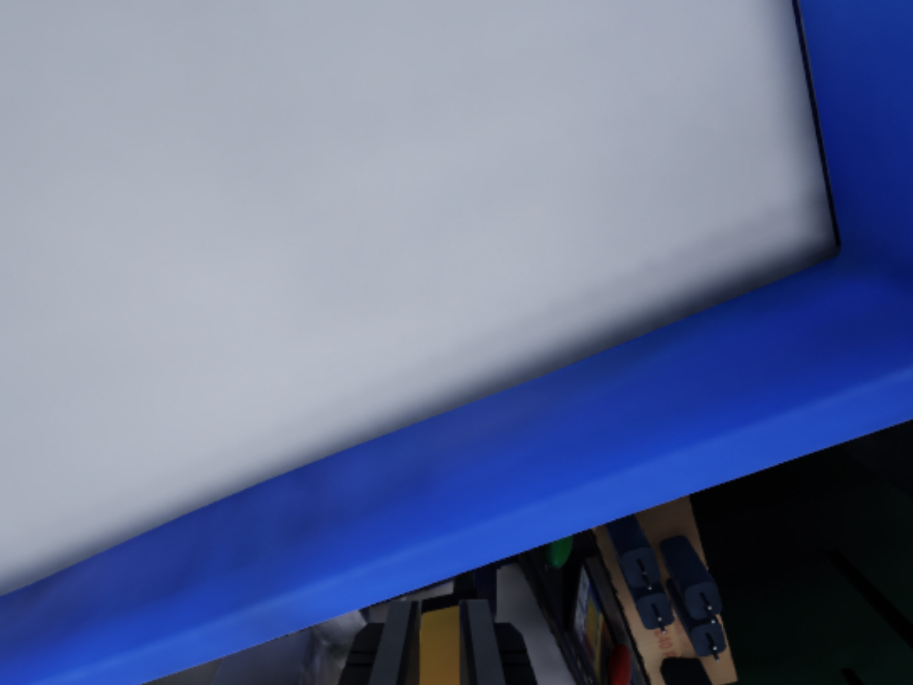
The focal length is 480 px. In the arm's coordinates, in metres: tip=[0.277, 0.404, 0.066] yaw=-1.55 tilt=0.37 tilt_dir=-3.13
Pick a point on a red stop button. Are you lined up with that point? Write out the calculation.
Red stop button: pixel (618, 653)
Spot straight below the gripper: (444, 395)
Gap right in the image ≈ 0.141 m
Gap up in the image ≈ -0.266 m
Image right, in the arm's axes = (cos(yaw), sin(yaw)) = (cos(-1.55), sin(-1.55)) = (0.021, -1.000)
Image up, in the arm's axes = (-sin(yaw), cos(yaw)) = (1.000, 0.021)
Move = gap right * image right + gap up * image up = 0.141 * (0.021, -1.000) + (-0.266) * (1.000, 0.021) = (-0.263, -0.147) m
New position = tip + move = (0.277, 0.404) + (-0.263, -0.147) = (0.014, 0.257) m
Length of the move = sqrt((-0.263)^2 + (-0.147)^2) = 0.301 m
Lined up (within 0.02 m)? 0.301 >= 0.02, so no
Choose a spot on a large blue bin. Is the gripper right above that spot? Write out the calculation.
Large blue bin: pixel (94, 630)
Spot straight below the gripper: (444, 395)
Gap right in the image ≈ -0.159 m
Gap up in the image ≈ -0.093 m
Image right, in the arm's axes = (cos(yaw), sin(yaw)) = (cos(-1.55), sin(-1.55)) = (0.021, -1.000)
Image up, in the arm's axes = (-sin(yaw), cos(yaw)) = (1.000, 0.021)
Move = gap right * image right + gap up * image up = -0.159 * (0.021, -1.000) + (-0.093) * (1.000, 0.021) = (-0.096, 0.157) m
New position = tip + move = (0.277, 0.404) + (-0.096, 0.157) = (0.181, 0.561) m
Length of the move = sqrt((-0.096)^2 + 0.157^2) = 0.184 m
Lined up (within 0.02 m)? 0.184 >= 0.02, so no
